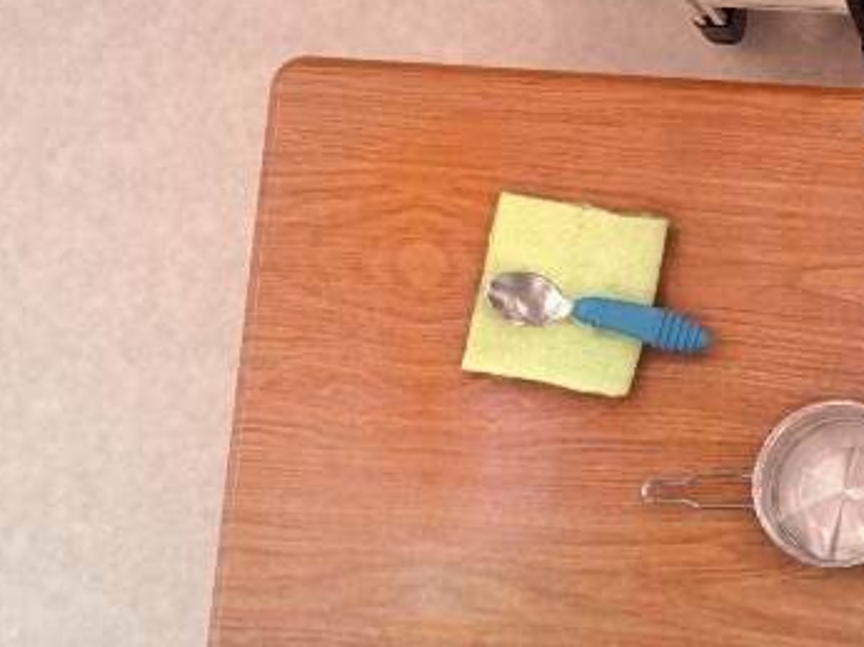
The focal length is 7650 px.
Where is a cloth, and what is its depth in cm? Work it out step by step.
Location: (618, 251)
Endpoints: (548, 381), (582, 202)
Apparent size = √((582 - 548)² + (381 - 202)²) = 182 px
Actual size ≈ 11.0 cm
Depth = focal length · actual size / apparent size = 7650 · 11.0 / 182 = 462.4 cm
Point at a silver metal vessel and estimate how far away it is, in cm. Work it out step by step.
Location: (825, 505)
Endpoints: (764, 442), (822, 566)
Apparent size = √((822 - 764)² + (566 - 442)²) = 137 px
Actual size ≈ 8.2 cm
Depth = focal length · actual size / apparent size = 7650 · 8.2 / 137 = 457.9 cm
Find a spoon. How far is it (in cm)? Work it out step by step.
Location: (525, 308)
Endpoints: (484, 292), (701, 328)
Apparent size = √((701 - 484)² + (328 - 292)²) = 220 px
Actual size ≈ 13.3 cm
Depth = focal length · actual size / apparent size = 7650 · 13.3 / 220 = 462.5 cm
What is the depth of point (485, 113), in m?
4.59
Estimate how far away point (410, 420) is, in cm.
454.9
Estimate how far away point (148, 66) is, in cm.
530.5
